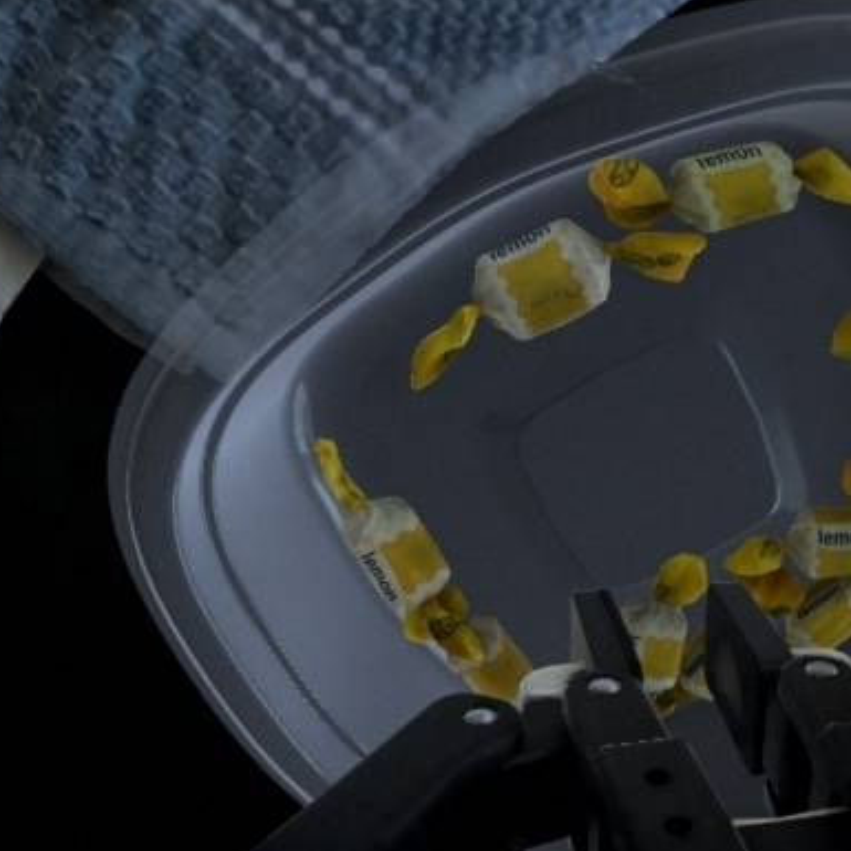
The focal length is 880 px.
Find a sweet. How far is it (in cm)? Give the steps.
Pixel: (832, 533)
Edges: (836, 506), (842, 574)
Apparent span = sqrt((842 - 836)^2 + (574 - 506)^2) = 68 px
Real span ≈ 1.5 cm
Depth = focal length * real span / apparent span = 880 * 1.5 / 68 = 19.4 cm
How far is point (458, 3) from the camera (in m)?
0.132
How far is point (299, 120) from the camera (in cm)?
14.4
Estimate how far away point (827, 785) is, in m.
0.104
